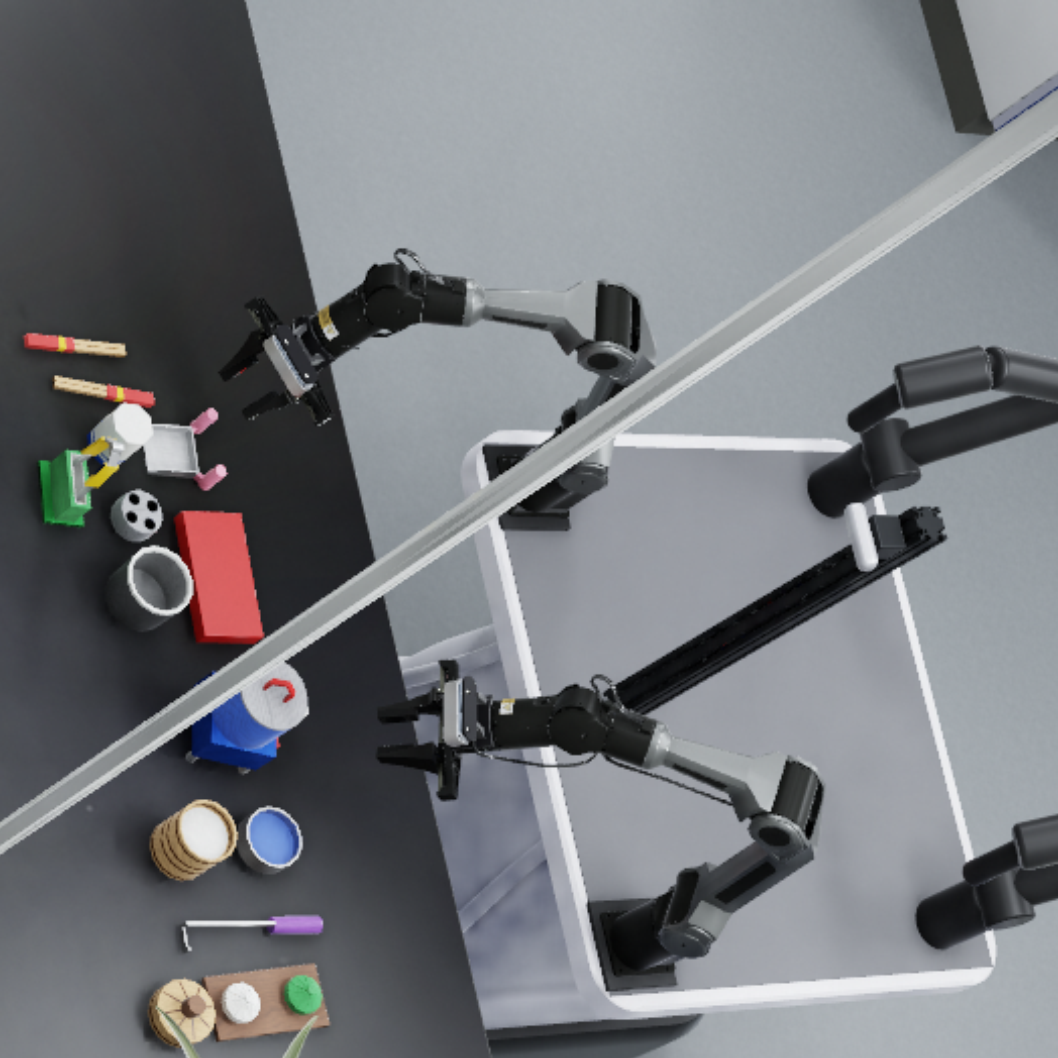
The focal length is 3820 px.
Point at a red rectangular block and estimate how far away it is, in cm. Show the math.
Location: (202, 548)
Endpoints: (207, 513), (230, 643)
Span in pixels = √((230 - 207)² + (643 - 513)²) = 132 px
Physical span ≈ 15.9 cm
Distance = focal length × physical span / span in pixels = 3820 × 15.9 / 132 = 460.1 cm
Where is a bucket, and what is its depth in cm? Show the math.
Location: (138, 582)
Endpoints: (113, 615), (183, 563)
Span in pixels = √((183 - 113)² + (615 - 563)²) = 87 px
Physical span ≈ 10.0 cm
Distance = focal length × physical span / span in pixels = 3820 × 10.0 / 87 = 439.1 cm
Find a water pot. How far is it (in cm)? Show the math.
Location: (271, 834)
Endpoints: (268, 807), (268, 874)
Span in pixels = 874 - 807 = 67 px
Physical span ≈ 8.0 cm
Distance = focal length × physical span / span in pixels = 3820 × 8.0 / 67 = 456.1 cm
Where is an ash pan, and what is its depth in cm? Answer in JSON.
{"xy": [170, 453], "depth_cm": 448.6}
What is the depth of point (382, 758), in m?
4.308
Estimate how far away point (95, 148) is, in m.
4.580
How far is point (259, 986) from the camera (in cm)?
430.1
